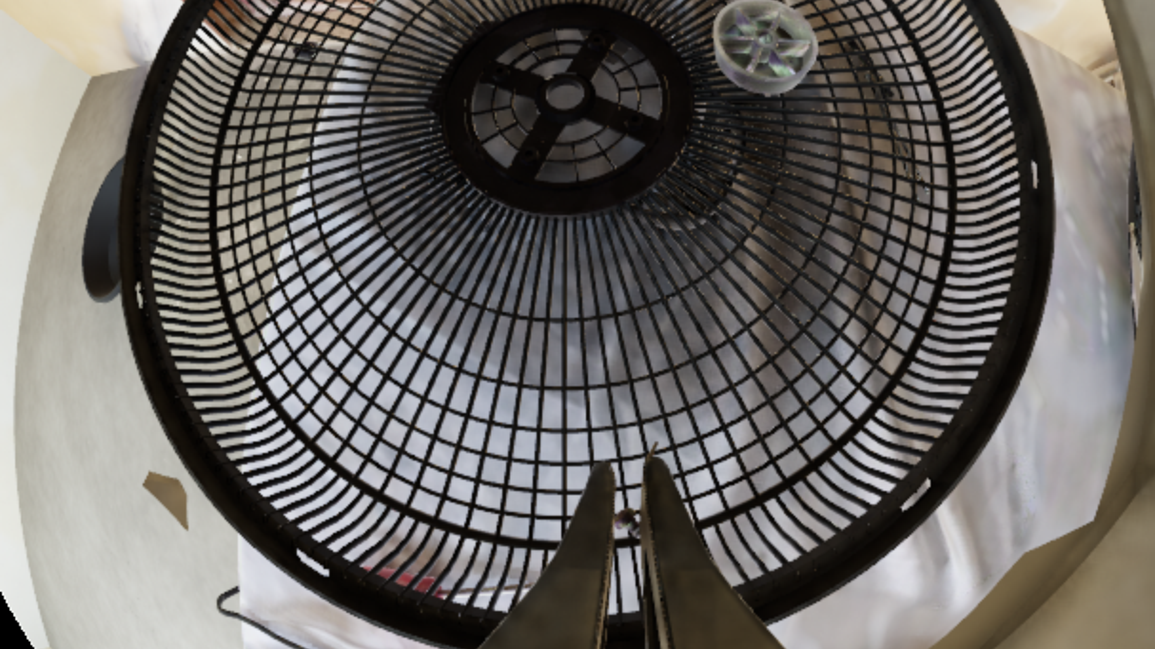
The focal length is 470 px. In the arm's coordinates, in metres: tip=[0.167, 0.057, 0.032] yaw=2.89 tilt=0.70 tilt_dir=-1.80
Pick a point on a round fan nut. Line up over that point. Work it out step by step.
Round fan nut: at (762, 31)
Going straight down, the gripper lands at: (631, 422)
Gap right in the image ≈ 0.063 m
Gap up in the image ≈ 0.184 m
Image right, in the arm's axes = (cos(yaw), sin(yaw)) = (cos(2.89), sin(2.89)) = (-0.969, 0.249)
Image up, in the arm's axes = (-sin(yaw), cos(yaw)) = (-0.249, -0.969)
Move = gap right × image right + gap up × image up = 0.063 × (-0.969, 0.249) + 0.184 × (-0.249, -0.969) = (-0.107, -0.163) m
Goal = tip + move = (0.167, 0.057) + (-0.107, -0.163) = (0.060, -0.106) m
Distance to move = √((-0.107)² + (-0.163)²) = 0.195 m
Already lined up (within 0.02 m)? 0.195 ≥ 0.02, so no
